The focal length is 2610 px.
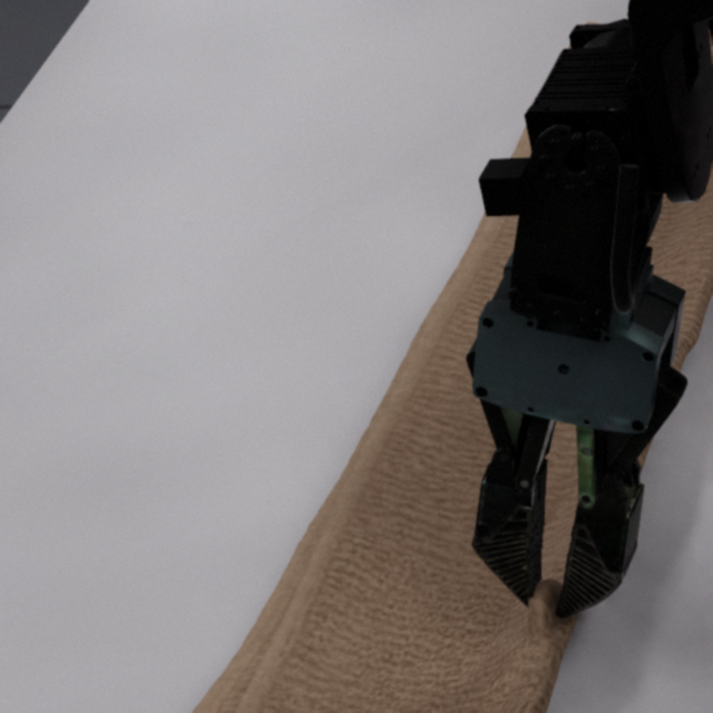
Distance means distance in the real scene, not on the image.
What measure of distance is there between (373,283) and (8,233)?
254 mm

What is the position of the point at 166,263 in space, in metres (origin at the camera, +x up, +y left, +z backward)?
(0.057, 0.116, -1.598)

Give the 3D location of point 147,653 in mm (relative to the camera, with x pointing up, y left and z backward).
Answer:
(-144, 101, -1266)

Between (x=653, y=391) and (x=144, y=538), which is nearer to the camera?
(x=653, y=391)

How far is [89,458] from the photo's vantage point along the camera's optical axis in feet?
4.66

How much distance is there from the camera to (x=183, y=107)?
1.78m

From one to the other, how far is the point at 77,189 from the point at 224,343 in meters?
0.23

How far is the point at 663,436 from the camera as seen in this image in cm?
138.3

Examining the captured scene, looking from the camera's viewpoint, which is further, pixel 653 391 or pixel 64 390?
pixel 64 390

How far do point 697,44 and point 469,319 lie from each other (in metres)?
0.47

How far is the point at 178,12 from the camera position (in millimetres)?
1922

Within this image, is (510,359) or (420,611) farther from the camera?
(420,611)

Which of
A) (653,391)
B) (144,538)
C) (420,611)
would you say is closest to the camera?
(653,391)

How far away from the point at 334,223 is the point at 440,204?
0.07 metres

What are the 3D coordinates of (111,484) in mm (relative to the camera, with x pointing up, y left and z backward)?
(-68, 131, -1396)

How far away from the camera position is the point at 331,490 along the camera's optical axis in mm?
1370

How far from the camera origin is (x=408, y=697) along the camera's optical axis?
3.932ft

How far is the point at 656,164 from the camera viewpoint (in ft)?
3.32

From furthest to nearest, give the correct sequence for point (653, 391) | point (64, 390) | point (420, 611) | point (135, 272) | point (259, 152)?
point (259, 152) → point (135, 272) → point (64, 390) → point (420, 611) → point (653, 391)

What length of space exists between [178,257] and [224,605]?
363 mm

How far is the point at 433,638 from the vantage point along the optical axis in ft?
4.06

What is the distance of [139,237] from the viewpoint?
5.347 feet

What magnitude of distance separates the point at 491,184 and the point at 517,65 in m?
0.78
